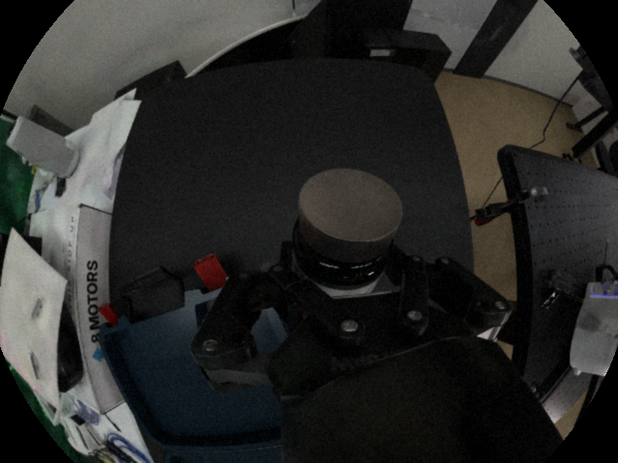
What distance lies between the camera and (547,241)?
231mm

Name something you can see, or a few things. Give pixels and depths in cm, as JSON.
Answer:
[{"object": "white flat panel", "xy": [58, 284], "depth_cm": 19.3}]

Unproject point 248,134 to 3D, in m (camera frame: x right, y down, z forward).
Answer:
(-0.104, -0.167, 0.359)

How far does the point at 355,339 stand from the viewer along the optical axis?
0.223 feet

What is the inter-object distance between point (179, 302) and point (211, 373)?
0.32 meters

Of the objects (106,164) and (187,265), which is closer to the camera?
(187,265)

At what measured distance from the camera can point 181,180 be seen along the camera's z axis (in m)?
0.35

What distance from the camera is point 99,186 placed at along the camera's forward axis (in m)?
0.38

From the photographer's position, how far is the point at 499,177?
3.596 ft

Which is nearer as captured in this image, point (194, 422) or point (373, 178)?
point (373, 178)

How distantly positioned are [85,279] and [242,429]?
1.293 feet

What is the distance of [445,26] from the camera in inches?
31.57

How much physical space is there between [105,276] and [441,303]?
542 mm

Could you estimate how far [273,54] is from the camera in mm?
821

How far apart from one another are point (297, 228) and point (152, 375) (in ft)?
1.38

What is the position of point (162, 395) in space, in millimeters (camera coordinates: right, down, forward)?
(-274, 308, 283)

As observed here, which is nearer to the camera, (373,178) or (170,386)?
(373,178)

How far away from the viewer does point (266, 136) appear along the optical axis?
0.36 metres
